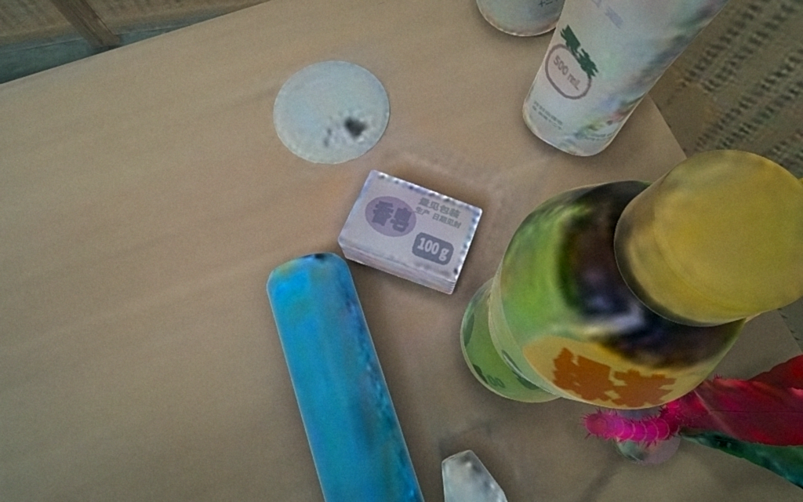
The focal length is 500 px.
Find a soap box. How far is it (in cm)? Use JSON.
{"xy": [387, 237], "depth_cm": 26.6}
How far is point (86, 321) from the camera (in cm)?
29.1
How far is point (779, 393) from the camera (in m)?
0.159
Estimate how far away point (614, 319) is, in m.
0.118
